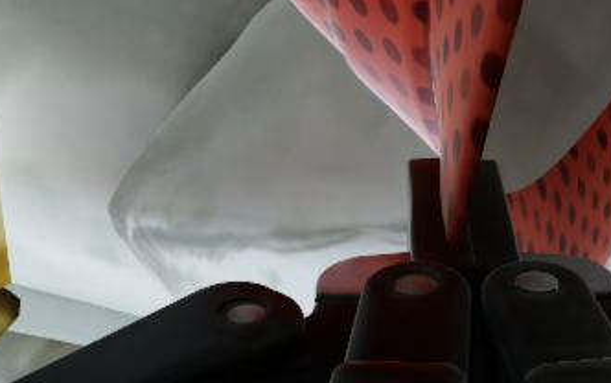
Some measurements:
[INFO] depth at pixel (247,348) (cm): 11
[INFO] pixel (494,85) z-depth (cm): 12
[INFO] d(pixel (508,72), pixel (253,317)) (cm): 15
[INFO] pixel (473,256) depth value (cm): 13
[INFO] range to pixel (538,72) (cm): 26
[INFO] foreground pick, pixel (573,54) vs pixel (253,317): pixel (253,317)
